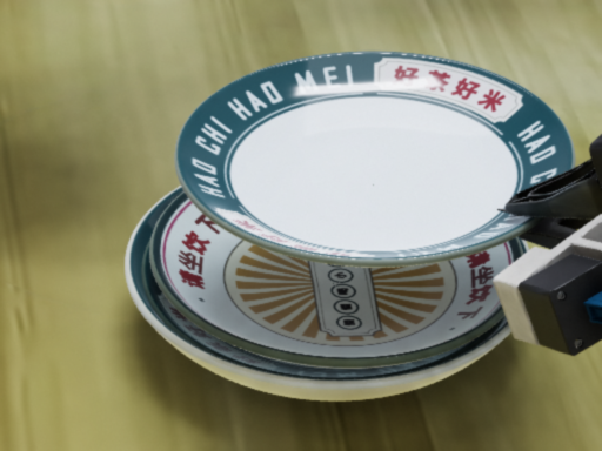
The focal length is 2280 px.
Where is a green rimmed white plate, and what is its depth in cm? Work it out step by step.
Pixel: (321, 186)
Edges: (174, 159), (575, 159)
Size in the image = 575 - 174 = 401 px
True size ≈ 18.8 cm
Distance = focal length * true size / size in the image = 2280 * 18.8 / 401 = 106.9 cm
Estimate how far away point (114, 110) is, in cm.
134.6
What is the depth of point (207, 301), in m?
1.122
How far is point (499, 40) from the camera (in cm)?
143.0
